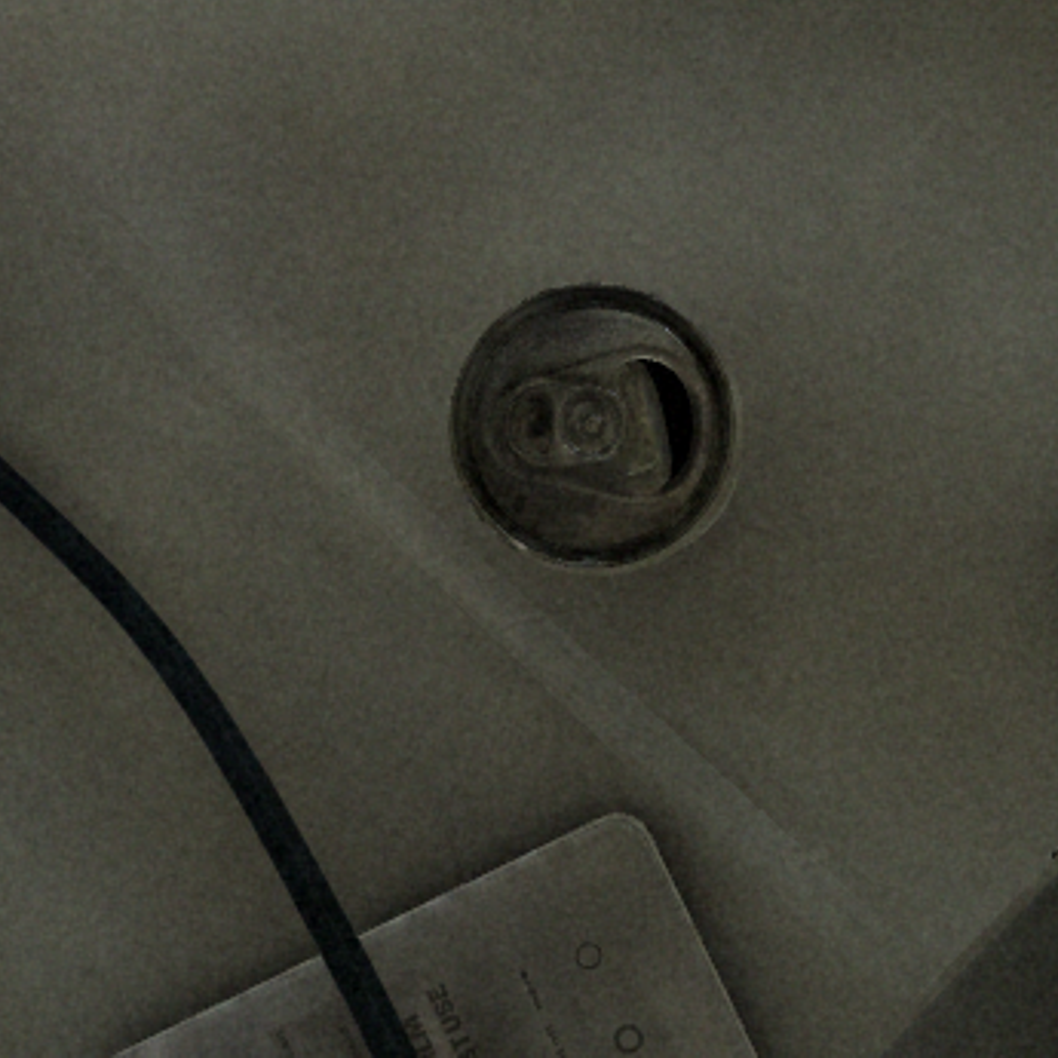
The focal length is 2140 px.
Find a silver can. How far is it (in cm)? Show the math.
Position in the image: (633, 381)
Edges: (447, 429), (745, 429)
Span in the image = 745 - 447 = 298 px
True span ≈ 5.7 cm
Depth = focal length · true span / span in the image = 2140 · 5.7 / 298 = 40.9 cm
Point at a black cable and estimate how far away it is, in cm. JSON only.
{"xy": [292, 844], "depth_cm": 46.1}
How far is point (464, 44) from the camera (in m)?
0.563
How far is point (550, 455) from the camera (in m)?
0.403
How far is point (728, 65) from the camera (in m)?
0.563
